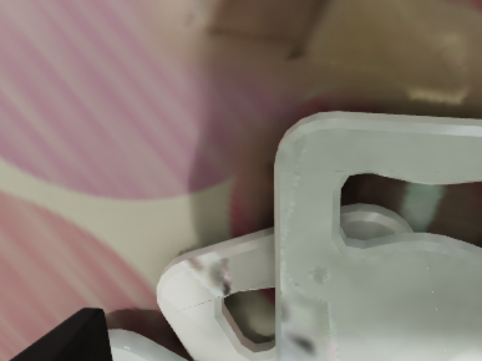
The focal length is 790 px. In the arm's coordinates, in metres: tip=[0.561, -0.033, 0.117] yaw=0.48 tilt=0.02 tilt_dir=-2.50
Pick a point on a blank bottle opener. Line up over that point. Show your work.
Blank bottle opener: at (355, 296)
Going straight down, the gripper lands at: (362, 259)
Offset right in the picture ≈ -0.001 m
Offset up in the picture ≈ -0.008 m
Picture right, in the arm's axes = (cos(yaw), sin(yaw)) = (cos(0.48), sin(0.48)) = (0.887, 0.462)
Picture up, in the arm's axes = (-sin(yaw), cos(yaw)) = (-0.462, 0.887)
Move = offset right × picture right + offset up × picture up = -0.001 × (0.887, 0.462) + (-0.008) × (-0.462, 0.887) = (0.003, -0.008) m
Target = tip + move = (0.561, -0.033) + (0.003, -0.008) = (0.564, -0.041) m
Distance to move = √(0.003² + (-0.008)²) = 0.009 m
Lined up to begin with (within 0.02 m)? 0.009 < 0.02, so yes
